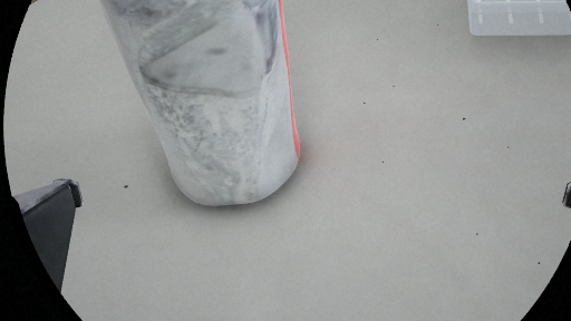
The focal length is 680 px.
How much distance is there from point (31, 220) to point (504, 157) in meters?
0.194

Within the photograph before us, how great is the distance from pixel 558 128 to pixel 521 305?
0.256ft

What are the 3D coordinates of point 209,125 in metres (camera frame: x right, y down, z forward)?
(-0.025, -0.011, 0.221)

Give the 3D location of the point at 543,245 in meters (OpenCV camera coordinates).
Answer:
(0.086, 0.028, 0.229)

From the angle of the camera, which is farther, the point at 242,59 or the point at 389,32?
the point at 389,32

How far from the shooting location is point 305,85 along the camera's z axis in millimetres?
289

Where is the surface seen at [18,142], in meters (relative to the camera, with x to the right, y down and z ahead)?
(-0.112, -0.008, 0.286)

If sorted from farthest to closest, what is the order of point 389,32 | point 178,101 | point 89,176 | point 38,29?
point 38,29 > point 389,32 > point 89,176 > point 178,101

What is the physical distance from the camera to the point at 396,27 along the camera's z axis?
30.6 cm

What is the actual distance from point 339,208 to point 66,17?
0.588ft

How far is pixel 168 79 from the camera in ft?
0.674

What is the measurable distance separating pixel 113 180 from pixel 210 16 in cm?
10.3

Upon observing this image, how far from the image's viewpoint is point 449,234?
0.235m

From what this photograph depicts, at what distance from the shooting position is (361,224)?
242mm

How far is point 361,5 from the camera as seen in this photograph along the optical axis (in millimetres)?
319

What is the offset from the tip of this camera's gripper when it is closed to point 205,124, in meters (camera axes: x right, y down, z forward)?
(-0.034, -0.016, 0.101)

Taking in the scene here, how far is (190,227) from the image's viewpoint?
249mm

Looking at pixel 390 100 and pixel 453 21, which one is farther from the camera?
pixel 453 21

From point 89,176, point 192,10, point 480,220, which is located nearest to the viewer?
point 192,10

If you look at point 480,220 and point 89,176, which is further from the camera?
point 89,176

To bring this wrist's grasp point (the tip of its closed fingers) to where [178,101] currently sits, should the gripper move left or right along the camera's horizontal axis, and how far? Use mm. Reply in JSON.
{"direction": "left", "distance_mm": 42}

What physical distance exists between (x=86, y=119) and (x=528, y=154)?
0.178 meters

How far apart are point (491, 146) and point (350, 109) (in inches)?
2.23

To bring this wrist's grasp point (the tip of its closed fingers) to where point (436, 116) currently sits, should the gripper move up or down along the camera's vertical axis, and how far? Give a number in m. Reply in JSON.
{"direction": "up", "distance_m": 0.022}

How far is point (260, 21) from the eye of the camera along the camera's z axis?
0.198m

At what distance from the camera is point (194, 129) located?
0.222 metres

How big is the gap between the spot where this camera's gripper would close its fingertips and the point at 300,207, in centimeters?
13.0
